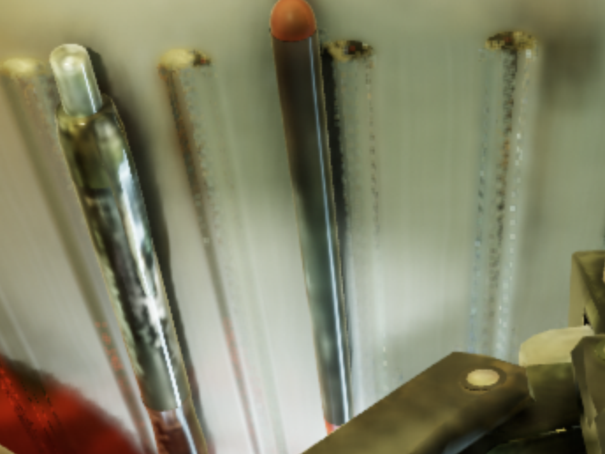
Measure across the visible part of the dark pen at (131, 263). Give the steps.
Physical size ≈ 1.1 cm
Endpoints: (102, 273), (156, 256)
Size in the image = √((156 - 102)² + (273 - 256)²) = 57 px
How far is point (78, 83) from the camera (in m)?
0.16
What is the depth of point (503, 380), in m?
0.12
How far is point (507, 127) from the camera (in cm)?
17.7
